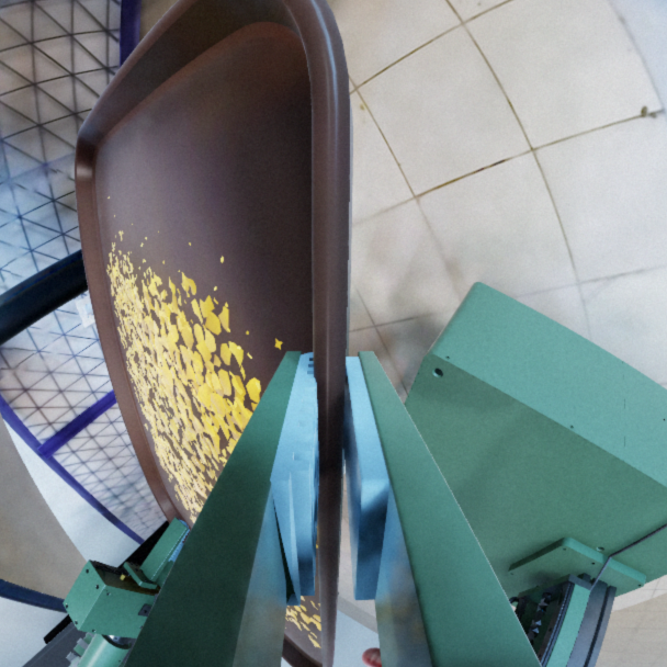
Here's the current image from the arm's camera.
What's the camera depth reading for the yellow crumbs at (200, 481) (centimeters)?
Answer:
19.3
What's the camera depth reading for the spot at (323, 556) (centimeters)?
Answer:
8.6
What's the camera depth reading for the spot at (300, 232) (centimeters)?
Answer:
7.9
